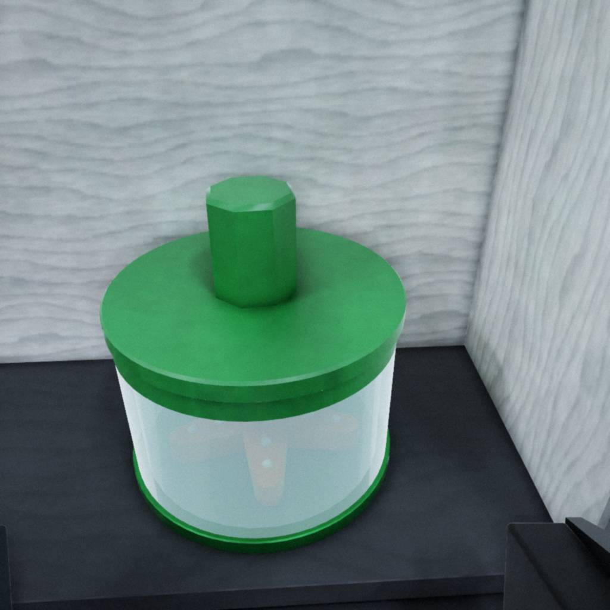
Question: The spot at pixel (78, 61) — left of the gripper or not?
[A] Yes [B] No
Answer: A

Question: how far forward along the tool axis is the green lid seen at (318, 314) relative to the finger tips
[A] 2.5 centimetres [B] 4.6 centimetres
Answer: A

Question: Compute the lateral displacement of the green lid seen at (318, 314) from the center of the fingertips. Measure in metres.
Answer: 0.011 metres to the right

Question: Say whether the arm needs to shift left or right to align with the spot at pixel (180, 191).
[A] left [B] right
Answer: A

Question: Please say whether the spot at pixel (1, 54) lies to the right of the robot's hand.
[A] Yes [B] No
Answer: B

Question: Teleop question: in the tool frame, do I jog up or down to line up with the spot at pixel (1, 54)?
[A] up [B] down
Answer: A

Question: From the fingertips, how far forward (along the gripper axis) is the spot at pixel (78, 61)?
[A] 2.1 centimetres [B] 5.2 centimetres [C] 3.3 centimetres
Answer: B

